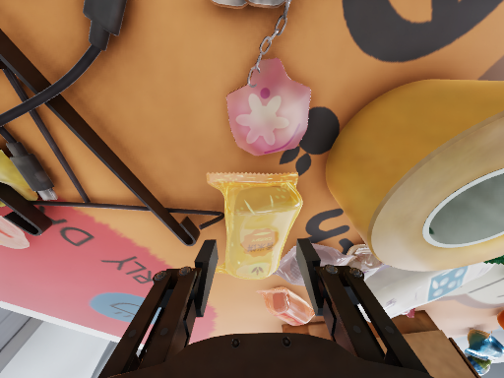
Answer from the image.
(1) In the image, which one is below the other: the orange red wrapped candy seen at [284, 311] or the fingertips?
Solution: The orange red wrapped candy seen at [284, 311] appears below the fingertips in the image.
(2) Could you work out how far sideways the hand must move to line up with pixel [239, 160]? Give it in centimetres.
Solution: Looks like 1.0 cm to the left.
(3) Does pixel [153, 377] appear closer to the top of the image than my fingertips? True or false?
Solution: False.
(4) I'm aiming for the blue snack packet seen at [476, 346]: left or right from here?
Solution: My answer: right.
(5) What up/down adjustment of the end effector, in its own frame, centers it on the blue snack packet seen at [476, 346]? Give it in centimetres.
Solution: Move 22.4 cm down.
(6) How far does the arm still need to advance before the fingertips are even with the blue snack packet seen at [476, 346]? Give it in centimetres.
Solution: About 6.8 cm along the axis.
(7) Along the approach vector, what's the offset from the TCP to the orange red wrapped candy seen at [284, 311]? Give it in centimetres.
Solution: 2.7 cm more.
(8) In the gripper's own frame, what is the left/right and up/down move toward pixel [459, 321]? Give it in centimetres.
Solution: Go 29.4 cm to the right and 18.7 cm down.
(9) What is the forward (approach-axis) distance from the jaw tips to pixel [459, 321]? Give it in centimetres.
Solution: Looks like 7.8 cm.
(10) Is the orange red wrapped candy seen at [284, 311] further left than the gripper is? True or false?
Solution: False.
